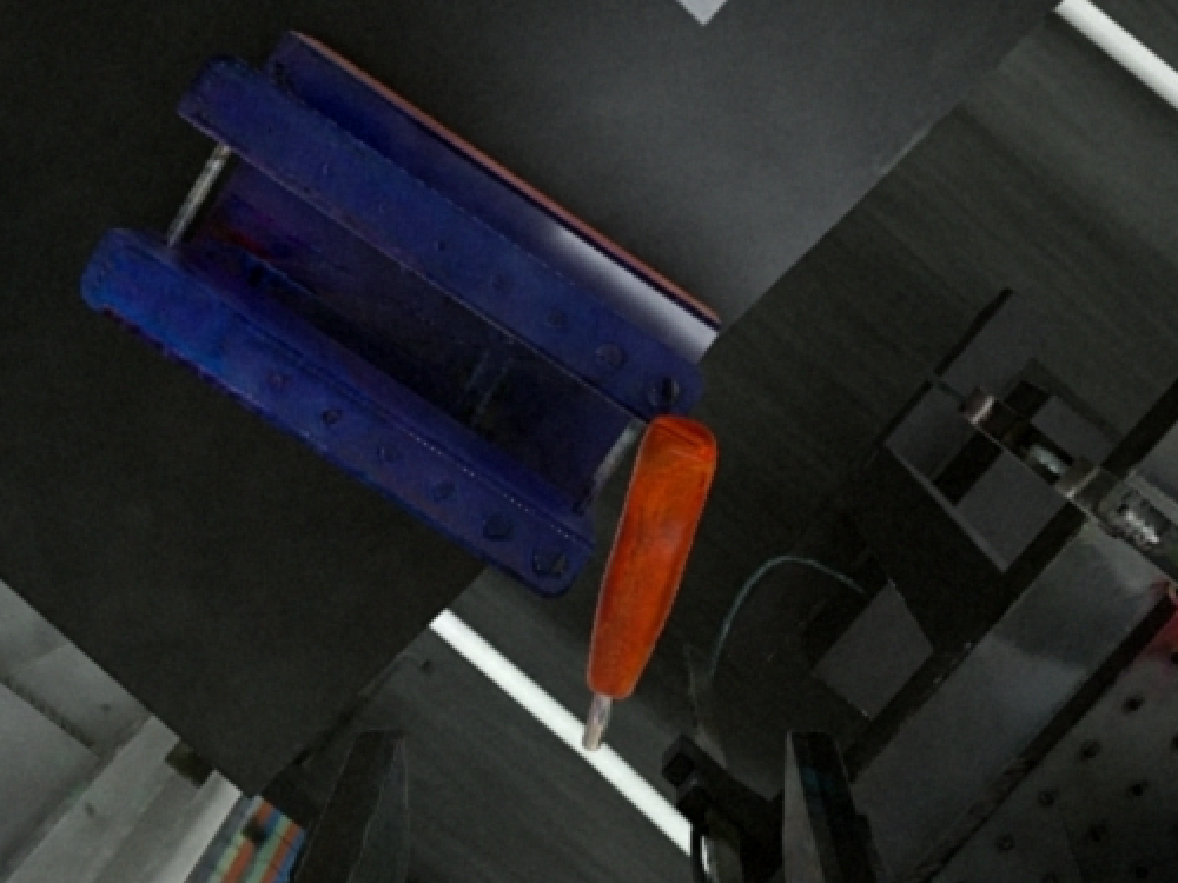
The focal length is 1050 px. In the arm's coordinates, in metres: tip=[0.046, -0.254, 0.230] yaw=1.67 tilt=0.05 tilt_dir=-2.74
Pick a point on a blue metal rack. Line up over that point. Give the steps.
Blue metal rack: at (366, 302)
Spot straight below the gripper: (626, 374)
Gap right in the picture ~ -0.104 m
Gap up in the picture ~ 0.028 m
Picture right, in the arm's axes = (cos(yaw), sin(yaw)) = (cos(1.67), sin(1.67)) = (-0.099, 0.995)
Picture up, in the arm's axes = (-sin(yaw), cos(yaw)) = (-0.995, -0.099)
Move = gap right * picture right + gap up * picture up = -0.104 * (-0.099, 0.995) + 0.028 * (-0.995, -0.099) = (-0.018, -0.106) m
Target = tip + move = (0.046, -0.254) + (-0.018, -0.106) = (0.028, -0.360) m
Length of the move = sqrt((-0.018)**2 + (-0.106)**2) = 0.108 m
Lined up already (within 0.02 m)? 0.108 >= 0.02, so no
